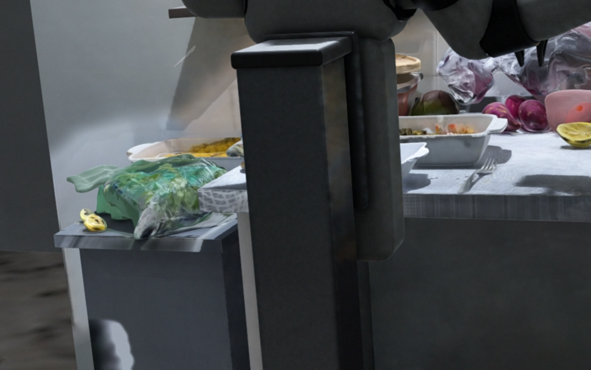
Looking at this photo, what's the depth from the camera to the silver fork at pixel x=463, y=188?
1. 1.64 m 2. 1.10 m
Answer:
1.
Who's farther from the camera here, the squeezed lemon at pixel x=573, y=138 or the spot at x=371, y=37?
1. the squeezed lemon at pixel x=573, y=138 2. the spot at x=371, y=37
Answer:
1.
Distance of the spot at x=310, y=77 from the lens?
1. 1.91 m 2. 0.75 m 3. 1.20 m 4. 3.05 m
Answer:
3.
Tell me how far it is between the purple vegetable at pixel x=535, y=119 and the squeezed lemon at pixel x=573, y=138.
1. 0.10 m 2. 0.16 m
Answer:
2.
